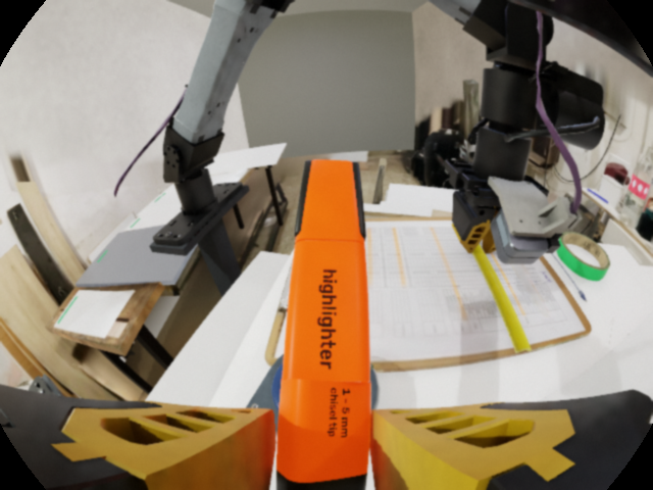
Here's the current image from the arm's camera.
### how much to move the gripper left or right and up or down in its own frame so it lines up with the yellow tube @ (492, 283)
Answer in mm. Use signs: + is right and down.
(168, -34)

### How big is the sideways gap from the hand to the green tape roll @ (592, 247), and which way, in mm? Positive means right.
389

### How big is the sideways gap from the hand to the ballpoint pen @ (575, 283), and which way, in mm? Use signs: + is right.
287

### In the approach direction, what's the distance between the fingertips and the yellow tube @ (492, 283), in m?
0.153

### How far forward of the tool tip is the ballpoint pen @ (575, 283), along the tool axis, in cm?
12.7

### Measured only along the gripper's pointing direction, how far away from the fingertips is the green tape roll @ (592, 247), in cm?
15.9

